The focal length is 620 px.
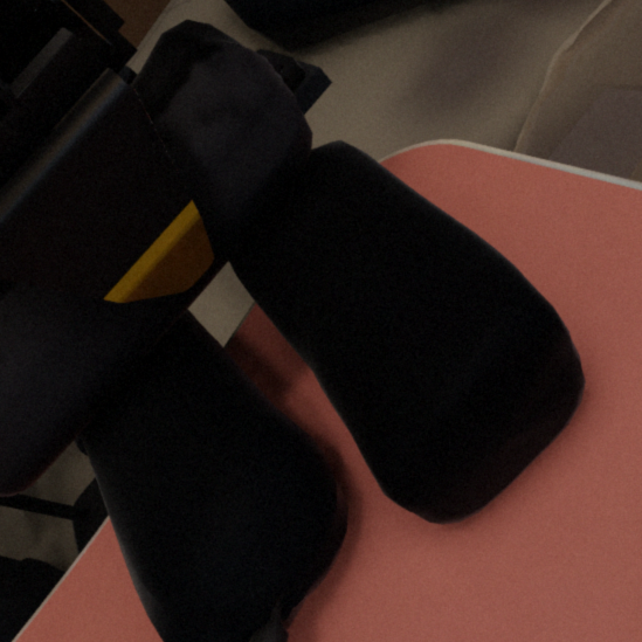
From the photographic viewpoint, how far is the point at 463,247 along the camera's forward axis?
162mm

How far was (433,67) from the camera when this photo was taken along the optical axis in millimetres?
808

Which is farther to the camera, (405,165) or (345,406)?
(405,165)

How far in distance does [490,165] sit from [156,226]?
14.4 centimetres

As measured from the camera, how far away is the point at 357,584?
0.629 feet

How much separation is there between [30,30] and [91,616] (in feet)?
0.75

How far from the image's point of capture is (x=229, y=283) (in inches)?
33.89

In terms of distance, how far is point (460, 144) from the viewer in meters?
0.27

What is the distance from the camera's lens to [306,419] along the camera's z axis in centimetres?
24.4

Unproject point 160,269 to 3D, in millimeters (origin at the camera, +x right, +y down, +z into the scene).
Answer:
(-44, -14, 178)

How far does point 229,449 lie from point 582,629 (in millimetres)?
104

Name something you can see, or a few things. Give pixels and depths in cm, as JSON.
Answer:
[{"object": "black rounded block", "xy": [480, 361], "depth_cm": 13.6}]

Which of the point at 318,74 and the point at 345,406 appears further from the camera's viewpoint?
the point at 318,74

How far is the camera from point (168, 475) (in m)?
0.19

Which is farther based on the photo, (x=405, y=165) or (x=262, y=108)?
(x=405, y=165)

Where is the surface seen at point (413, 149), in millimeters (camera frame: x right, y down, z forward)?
(44, -81, 289)

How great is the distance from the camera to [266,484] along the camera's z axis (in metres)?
0.17

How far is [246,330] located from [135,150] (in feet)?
0.50
